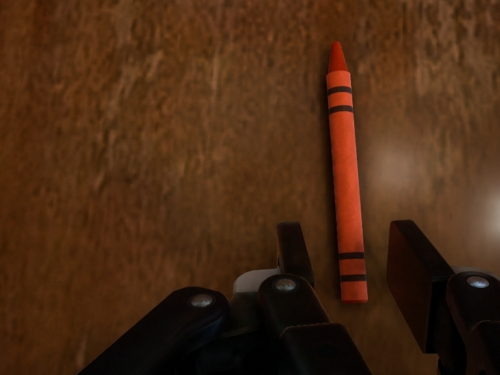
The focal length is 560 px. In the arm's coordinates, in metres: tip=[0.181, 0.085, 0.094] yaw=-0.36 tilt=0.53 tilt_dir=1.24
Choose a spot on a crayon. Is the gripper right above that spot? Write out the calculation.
Crayon: pixel (353, 239)
Going straight down, the gripper lands at: (336, 253)
Offset right in the image ≈ 0.004 m
Offset up in the image ≈ 0.004 m
Image right, in the arm's axes = (cos(yaw), sin(yaw)) = (cos(-0.36), sin(-0.36)) = (0.936, -0.352)
Image up, in the arm's axes = (-sin(yaw), cos(yaw)) = (0.352, 0.936)
Move = offset right · image right + offset up · image up = 0.004 · (0.936, -0.352) + 0.004 · (0.352, 0.936) = (0.005, 0.002) m
New position = tip + move = (0.181, 0.085) + (0.005, 0.002) = (0.186, 0.087) m
Length of the move = √(0.005² + 0.002²) = 0.005 m
Lined up (within 0.02 m)? 0.005 < 0.02, so yes
